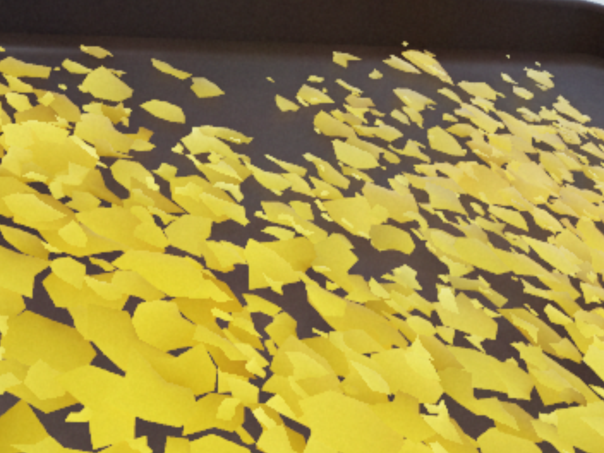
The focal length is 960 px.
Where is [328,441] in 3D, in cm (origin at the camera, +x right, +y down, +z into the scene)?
(0.3, 2.7, 12.1)

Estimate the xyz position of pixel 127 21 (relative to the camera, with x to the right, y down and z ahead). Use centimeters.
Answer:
(-3.7, -4.3, 20.4)

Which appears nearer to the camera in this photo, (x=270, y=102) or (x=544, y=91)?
(x=270, y=102)

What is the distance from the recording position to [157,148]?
0.177m

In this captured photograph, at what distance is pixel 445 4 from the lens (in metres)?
0.279

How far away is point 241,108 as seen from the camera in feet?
0.668

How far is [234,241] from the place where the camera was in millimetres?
162

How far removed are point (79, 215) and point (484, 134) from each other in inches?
5.13

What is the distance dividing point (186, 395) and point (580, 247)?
117mm

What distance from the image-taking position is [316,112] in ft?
0.712

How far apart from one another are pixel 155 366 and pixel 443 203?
0.312 ft

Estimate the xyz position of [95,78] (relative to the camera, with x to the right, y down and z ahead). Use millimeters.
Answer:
(-40, -29, 186)

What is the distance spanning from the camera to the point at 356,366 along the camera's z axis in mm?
137

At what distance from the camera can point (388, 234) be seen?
0.591 ft

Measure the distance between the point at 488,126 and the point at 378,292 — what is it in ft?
0.333

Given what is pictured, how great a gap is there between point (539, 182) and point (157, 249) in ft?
0.377

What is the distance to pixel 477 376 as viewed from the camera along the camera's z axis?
0.150 meters

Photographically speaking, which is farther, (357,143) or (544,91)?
(544,91)

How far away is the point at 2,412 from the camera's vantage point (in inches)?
4.42
